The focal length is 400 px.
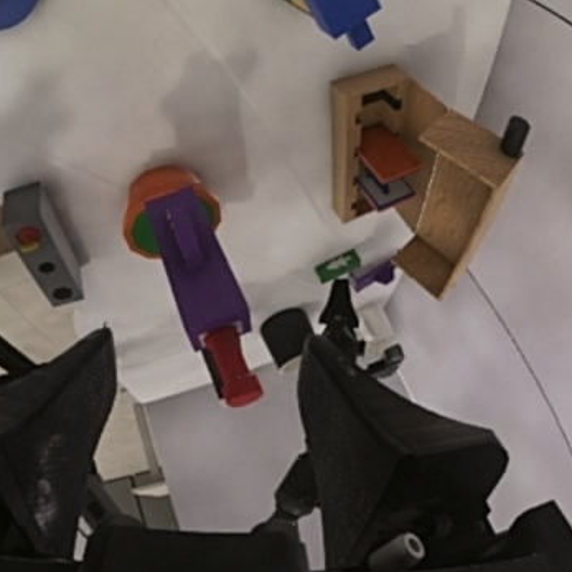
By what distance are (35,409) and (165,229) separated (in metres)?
0.182

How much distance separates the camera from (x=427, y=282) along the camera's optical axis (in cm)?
43.8

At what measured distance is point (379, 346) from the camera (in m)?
0.884

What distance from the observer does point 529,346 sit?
514mm

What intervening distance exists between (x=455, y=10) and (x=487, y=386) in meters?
0.574

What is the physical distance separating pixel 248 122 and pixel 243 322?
20.9cm

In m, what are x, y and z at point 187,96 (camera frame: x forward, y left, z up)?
(0.287, 0.075, 0.153)

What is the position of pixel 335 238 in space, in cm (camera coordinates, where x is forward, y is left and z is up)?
(56.8, -7.2, 6.8)

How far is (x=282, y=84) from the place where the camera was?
1.041 feet

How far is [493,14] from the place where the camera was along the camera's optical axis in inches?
13.10

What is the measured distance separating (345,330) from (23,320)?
1.563 meters

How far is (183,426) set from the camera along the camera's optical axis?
862 mm

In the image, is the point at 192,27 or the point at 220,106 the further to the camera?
the point at 220,106

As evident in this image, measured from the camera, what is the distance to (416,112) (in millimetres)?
350

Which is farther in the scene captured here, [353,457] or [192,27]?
[192,27]

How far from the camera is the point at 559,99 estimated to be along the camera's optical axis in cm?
33.8

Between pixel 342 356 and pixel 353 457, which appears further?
pixel 342 356
